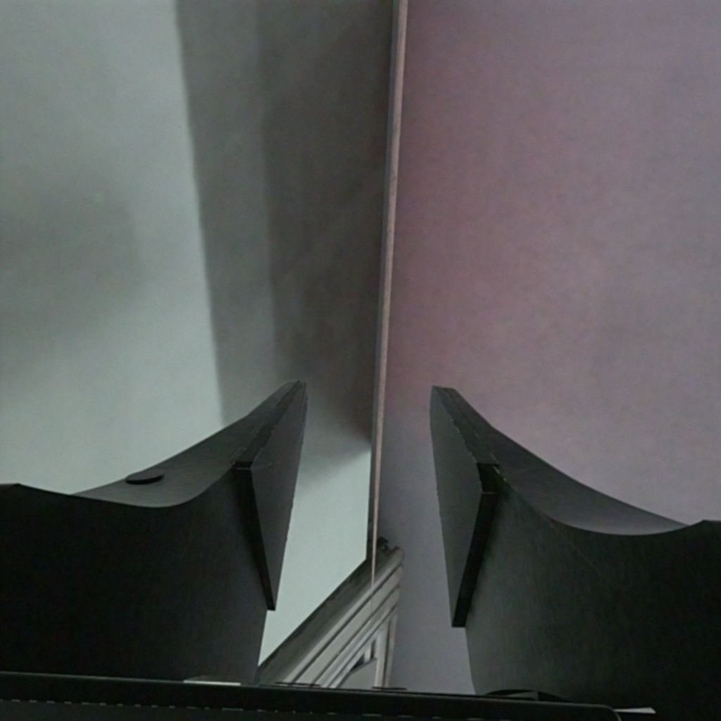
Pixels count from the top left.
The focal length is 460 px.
- In the direction the fingers point, how far is the surface at (312, 108) ahead of the jaws (centimetres)?
= 14.5
- how far ahead along the gripper direction is the surface at (455, 84)
(Unit: centimetres)
= 22.9
- Is the gap between the fingertips and the surface at (235, 160) smaller than 7 centimeters? Yes or no?
= no
- Which way should the end effector shift to line up with the surface at (455, 84), left or right?
= right
- Horizontally speaking, is the surface at (312, 108) right of the tool tip? Yes or no?
= no
